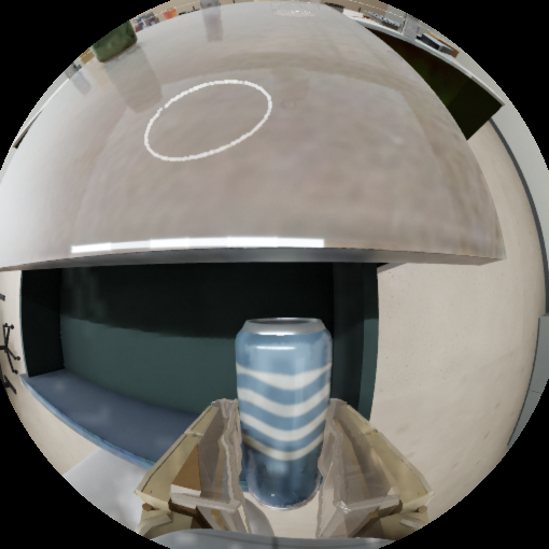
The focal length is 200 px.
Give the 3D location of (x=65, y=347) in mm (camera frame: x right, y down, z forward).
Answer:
(-411, 143, 223)

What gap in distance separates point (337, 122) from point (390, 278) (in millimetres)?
971

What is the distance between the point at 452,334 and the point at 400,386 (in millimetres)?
453

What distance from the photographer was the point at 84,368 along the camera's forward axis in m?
0.220

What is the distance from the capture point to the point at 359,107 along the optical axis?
0.060 metres

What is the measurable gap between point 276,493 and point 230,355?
172mm

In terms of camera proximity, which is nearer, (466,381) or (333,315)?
(333,315)

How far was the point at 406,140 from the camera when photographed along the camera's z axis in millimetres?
58

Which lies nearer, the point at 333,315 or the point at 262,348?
the point at 262,348

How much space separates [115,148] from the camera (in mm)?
58

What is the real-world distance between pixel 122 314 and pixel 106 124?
0.259 m

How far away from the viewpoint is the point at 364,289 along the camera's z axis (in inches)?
5.54

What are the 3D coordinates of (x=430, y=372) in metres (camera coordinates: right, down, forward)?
(0.864, 0.547, 0.793)

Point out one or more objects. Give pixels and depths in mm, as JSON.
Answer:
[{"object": "drink can", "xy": [296, 367], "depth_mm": 80}]

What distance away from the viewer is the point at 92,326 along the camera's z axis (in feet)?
0.757

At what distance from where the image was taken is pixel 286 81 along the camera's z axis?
0.206 ft

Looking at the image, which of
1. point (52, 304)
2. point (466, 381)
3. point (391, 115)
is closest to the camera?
point (391, 115)

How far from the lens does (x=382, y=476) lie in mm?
36
